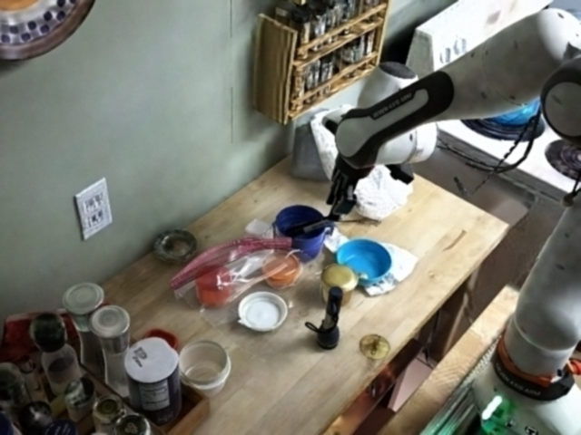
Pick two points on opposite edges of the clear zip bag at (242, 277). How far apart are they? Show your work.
Actual span ≈ 24.0 cm
Opposite edges: (214, 246), (294, 334)
Apparent span = √((294 − 214)² + (334 − 246)²) = 119 px
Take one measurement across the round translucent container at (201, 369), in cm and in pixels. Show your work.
Actual span ≈ 9.3 cm
Opposite edges: (179, 353), (226, 376)
Apparent span = √((226 − 179)² + (376 − 353)²) = 52 px
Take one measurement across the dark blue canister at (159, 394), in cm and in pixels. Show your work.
Actual span ≈ 8.5 cm
Opposite edges: (129, 400), (180, 391)
Apparent span = √((180 − 129)² + (400 − 391)²) = 52 px
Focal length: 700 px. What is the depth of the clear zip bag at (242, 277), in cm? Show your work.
Distance = focal length × actual span ÷ apparent span = 700 × 24.0 ÷ 119 = 141.2 cm
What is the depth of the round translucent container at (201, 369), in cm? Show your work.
Distance = focal length × actual span ÷ apparent span = 700 × 9.3 ÷ 52 = 125.2 cm
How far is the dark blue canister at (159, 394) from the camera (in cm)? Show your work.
Distance = focal length × actual span ÷ apparent span = 700 × 8.5 ÷ 52 = 114.4 cm
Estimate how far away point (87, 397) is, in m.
1.156
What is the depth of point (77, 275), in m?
1.352
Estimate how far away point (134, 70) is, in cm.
120.3
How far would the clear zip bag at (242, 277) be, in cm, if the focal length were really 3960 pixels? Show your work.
Distance = focal length × actual span ÷ apparent span = 3960 × 24.0 ÷ 119 = 798.7 cm
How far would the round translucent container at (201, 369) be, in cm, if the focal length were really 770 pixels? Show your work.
Distance = focal length × actual span ÷ apparent span = 770 × 9.3 ÷ 52 = 137.7 cm
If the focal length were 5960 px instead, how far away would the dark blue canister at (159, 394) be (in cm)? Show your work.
Distance = focal length × actual span ÷ apparent span = 5960 × 8.5 ÷ 52 = 974.2 cm
